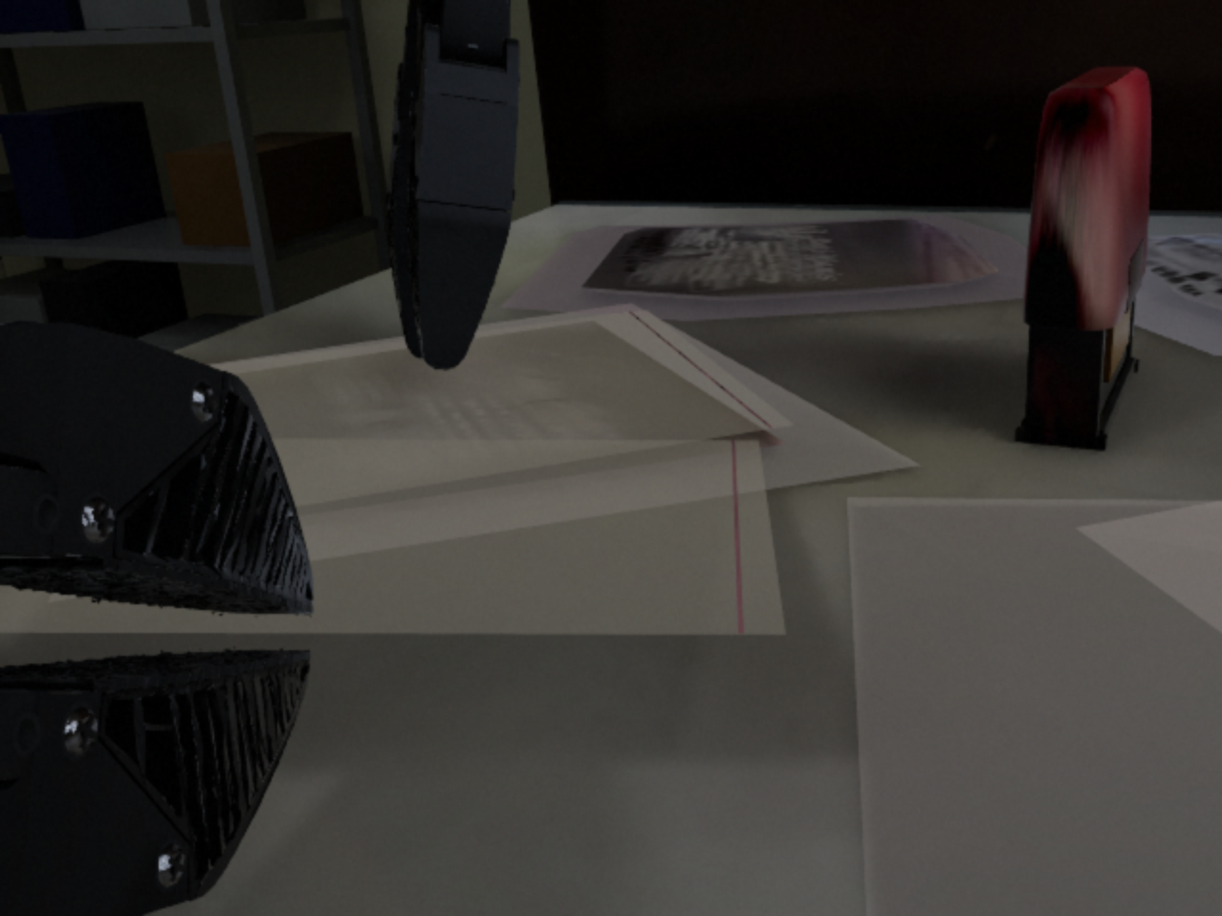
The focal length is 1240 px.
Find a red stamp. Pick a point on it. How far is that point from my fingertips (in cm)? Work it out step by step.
Where the fingertips would meet: pixel (283, 632), depth ≈ 19.6 cm
Red stamp: pixel (1071, 312), depth ≈ 31.9 cm
Ahead = object depth - fingertip depth = 31.9 - 19.6 = 12.3 cm
Right of the fingertips ≈ 15.8 cm
Down from the fingertips ≈ -6.5 cm
Distance = √(ahead² + right² + down²) = √(12.3² + 15.8² + (-6.5)²) = 21.1 cm
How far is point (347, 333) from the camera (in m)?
0.48
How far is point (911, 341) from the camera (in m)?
0.44
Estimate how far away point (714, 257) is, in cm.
55.1
